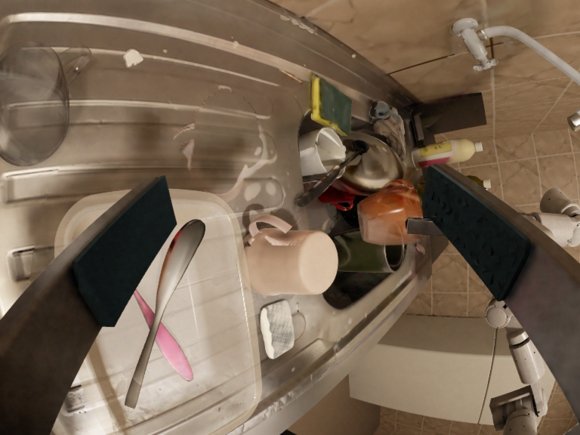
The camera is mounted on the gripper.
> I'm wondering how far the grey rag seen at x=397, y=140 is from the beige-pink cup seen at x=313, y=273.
18.7 in.
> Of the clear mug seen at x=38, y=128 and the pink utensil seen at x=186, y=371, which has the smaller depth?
The clear mug.
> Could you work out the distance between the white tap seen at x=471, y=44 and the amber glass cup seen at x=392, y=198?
14.5 in.
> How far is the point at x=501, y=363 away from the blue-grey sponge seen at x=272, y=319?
71.1 in.
